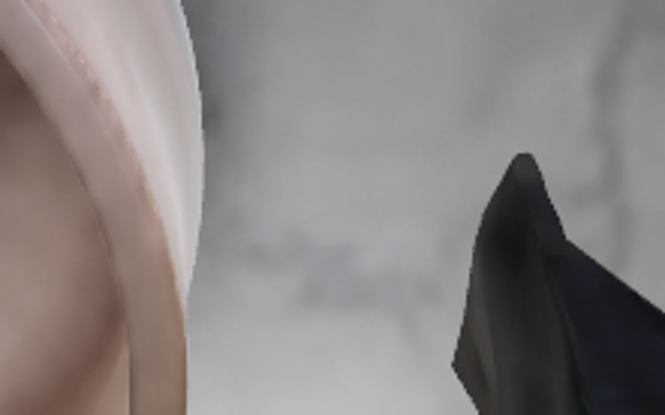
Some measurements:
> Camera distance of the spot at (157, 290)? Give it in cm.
Roughly 11.0 centimeters
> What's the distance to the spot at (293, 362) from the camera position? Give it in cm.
Roughly 18.1 centimeters
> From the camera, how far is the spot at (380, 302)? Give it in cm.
Roughly 17.7 centimeters
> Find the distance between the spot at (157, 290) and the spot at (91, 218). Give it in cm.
Roughly 5.4 centimeters
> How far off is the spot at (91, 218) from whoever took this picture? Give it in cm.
Roughly 16.3 centimeters
